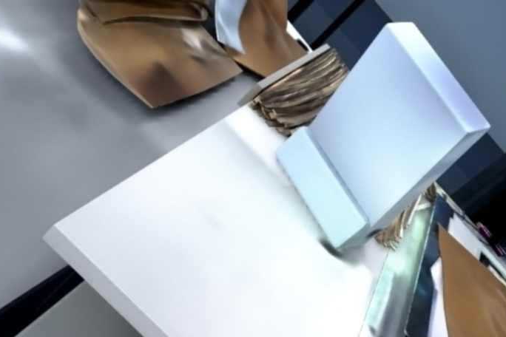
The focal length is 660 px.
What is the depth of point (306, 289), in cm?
68.7
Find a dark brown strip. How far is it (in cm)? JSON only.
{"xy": [280, 99], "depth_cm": 89.1}
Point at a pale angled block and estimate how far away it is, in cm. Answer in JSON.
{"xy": [370, 162], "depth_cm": 75.3}
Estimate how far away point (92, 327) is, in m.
0.610
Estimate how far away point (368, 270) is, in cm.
82.0
